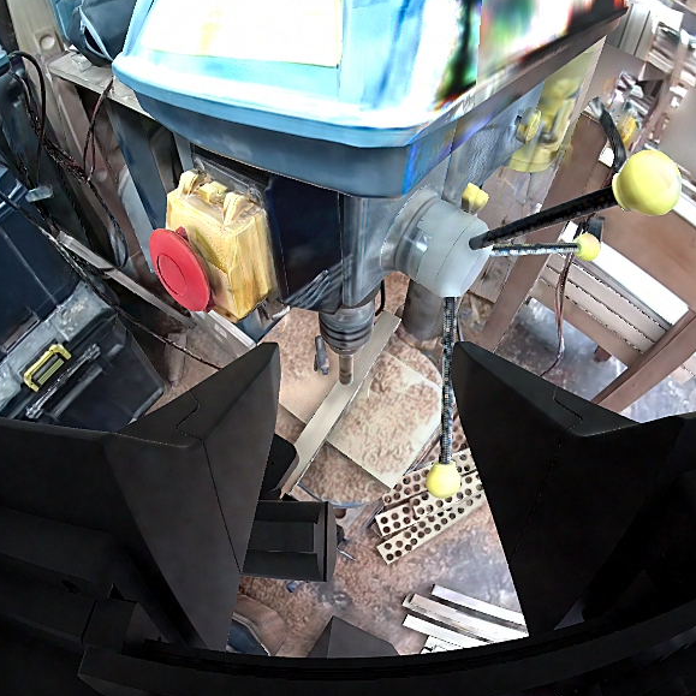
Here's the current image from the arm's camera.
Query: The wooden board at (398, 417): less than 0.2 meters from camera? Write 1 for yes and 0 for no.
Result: 0
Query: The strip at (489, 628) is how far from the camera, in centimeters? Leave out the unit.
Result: 73.8
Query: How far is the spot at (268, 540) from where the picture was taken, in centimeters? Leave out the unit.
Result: 24.0
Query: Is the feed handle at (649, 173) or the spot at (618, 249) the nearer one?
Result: feed handle at (649, 173)
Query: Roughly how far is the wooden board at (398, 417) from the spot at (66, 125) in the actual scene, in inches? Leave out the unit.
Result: 37.4
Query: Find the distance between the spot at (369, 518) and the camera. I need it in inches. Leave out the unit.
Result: 33.5
